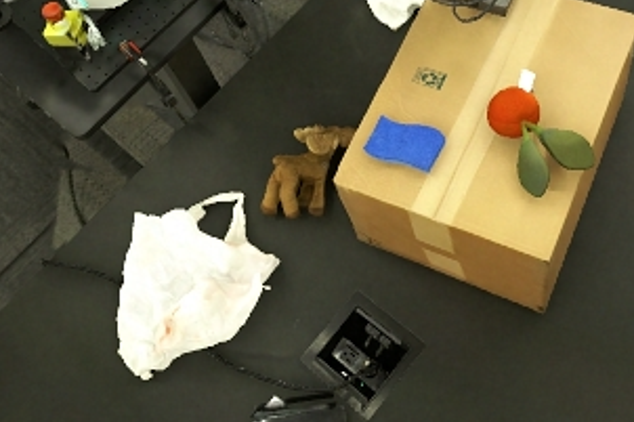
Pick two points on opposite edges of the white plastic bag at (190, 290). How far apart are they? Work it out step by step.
True size ≈ 26.5 cm
Edge pixels: (154, 216), (217, 344)
Size in the image = √((217 − 154)² + (344 − 216)²) = 143 px
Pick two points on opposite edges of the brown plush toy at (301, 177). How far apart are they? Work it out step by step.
True size ≈ 18.9 cm
Edge pixels: (287, 216), (321, 126)
Size in the image = √((321 − 287)² + (216 − 126)²) = 96 px
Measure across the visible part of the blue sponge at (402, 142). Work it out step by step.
True size ≈ 11.6 cm
Edge pixels: (371, 133), (440, 153)
Size in the image = √((440 − 371)² + (153 − 133)²) = 72 px
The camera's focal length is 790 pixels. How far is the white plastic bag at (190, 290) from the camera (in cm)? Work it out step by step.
Depth = focal length × true size / size in the image = 790 × 26.5 / 143 = 146.4 cm
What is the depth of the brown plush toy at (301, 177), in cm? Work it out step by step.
Depth = focal length × true size / size in the image = 790 × 18.9 / 96 = 155.5 cm
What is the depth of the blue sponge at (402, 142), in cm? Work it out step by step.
Depth = focal length × true size / size in the image = 790 × 11.6 / 72 = 127.3 cm
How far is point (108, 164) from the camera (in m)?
2.542
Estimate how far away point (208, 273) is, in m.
1.452
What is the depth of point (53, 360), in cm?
147.3
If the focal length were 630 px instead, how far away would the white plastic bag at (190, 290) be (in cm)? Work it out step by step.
Depth = focal length × true size / size in the image = 630 × 26.5 / 143 = 116.7 cm
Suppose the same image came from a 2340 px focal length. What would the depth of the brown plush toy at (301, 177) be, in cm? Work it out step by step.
Depth = focal length × true size / size in the image = 2340 × 18.9 / 96 = 460.7 cm
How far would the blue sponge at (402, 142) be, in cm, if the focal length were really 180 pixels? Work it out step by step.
Depth = focal length × true size / size in the image = 180 × 11.6 / 72 = 29.0 cm
